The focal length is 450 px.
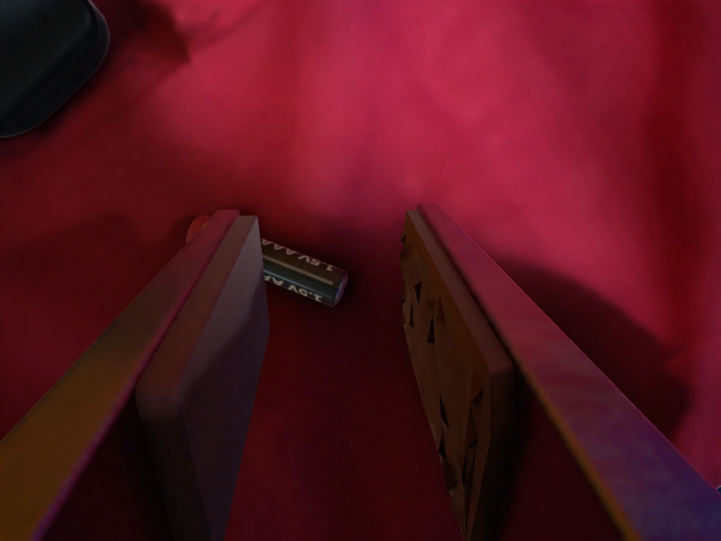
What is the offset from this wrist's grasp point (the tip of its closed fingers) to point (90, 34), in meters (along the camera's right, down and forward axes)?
(-0.065, -0.061, 0.040)

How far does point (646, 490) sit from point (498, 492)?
17 mm

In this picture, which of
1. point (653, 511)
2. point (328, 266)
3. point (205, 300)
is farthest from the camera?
point (328, 266)

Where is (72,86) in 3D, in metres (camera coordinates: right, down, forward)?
(-0.079, -0.051, 0.125)

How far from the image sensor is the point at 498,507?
0.131 feet

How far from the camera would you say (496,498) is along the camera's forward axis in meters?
0.04

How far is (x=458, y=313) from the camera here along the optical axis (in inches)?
1.69

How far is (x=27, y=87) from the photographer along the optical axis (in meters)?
0.12

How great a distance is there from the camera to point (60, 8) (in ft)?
0.37

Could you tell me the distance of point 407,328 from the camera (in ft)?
0.24

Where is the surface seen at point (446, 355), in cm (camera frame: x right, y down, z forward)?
(0.9, 0.9, 4.7)

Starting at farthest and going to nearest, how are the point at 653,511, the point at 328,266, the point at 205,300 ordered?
the point at 328,266 > the point at 205,300 > the point at 653,511

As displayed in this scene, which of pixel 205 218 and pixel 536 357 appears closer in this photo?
pixel 536 357

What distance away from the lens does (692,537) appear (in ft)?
0.07

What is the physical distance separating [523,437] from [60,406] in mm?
33

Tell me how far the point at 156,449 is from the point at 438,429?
3.1cm

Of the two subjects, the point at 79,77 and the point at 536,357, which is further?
the point at 79,77

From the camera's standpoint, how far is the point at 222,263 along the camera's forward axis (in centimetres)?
5.4

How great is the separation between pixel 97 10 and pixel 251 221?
0.310ft

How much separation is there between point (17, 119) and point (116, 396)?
0.413ft

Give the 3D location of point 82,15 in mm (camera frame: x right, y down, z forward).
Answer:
(-70, -64, 114)

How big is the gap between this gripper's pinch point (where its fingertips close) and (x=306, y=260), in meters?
0.04

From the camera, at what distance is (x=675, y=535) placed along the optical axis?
0.02m

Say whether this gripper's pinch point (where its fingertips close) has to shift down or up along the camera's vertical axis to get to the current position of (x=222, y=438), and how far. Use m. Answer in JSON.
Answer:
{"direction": "down", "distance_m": 0.017}

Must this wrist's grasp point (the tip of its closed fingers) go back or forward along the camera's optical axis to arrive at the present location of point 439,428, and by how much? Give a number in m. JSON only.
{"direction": "back", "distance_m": 0.024}

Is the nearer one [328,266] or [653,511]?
[653,511]
